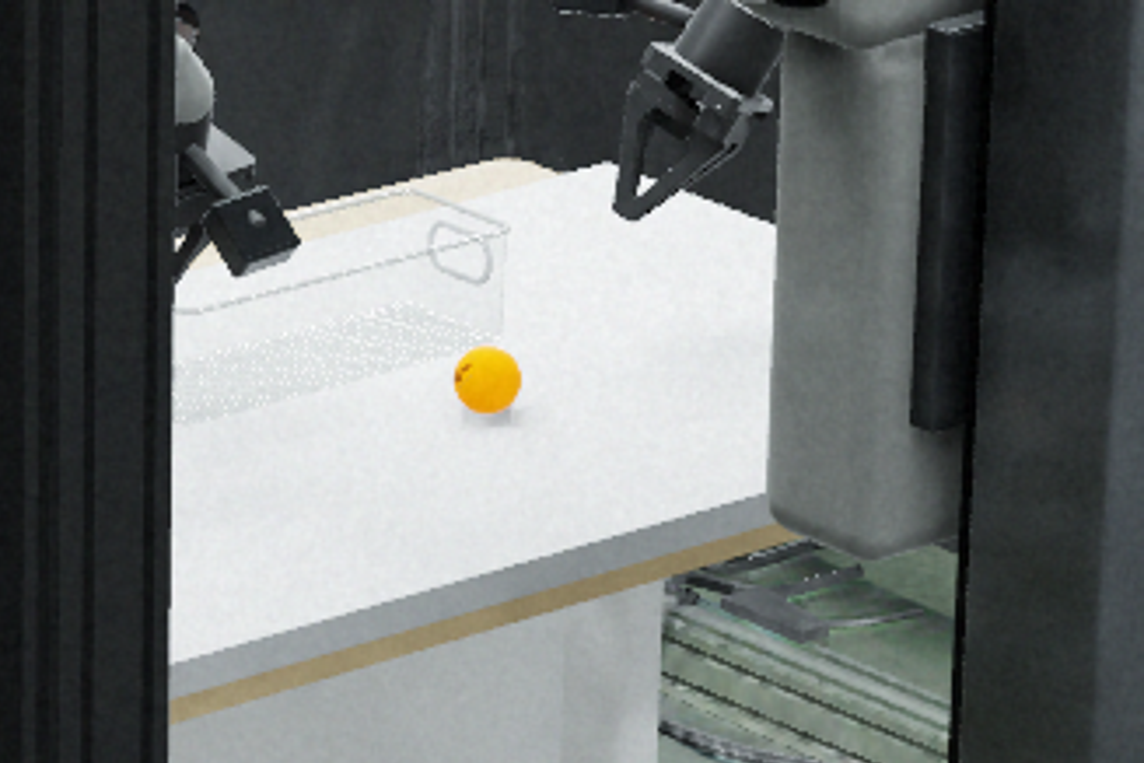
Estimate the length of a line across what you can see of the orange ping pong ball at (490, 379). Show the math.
True span ≈ 4.0 cm
Edge pixels: (451, 379), (520, 379)
Apparent span = 520 - 451 = 69 px
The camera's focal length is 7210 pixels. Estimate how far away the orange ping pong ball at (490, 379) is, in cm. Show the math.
Distance from the camera = focal length × true span / apparent span = 7210 × 4.0 / 69 = 418.0 cm
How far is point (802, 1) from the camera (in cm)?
369.6
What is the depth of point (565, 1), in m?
4.299
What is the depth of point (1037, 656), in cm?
374.7
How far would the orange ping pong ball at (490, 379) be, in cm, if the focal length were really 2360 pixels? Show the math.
Distance from the camera = focal length × true span / apparent span = 2360 × 4.0 / 69 = 136.8 cm
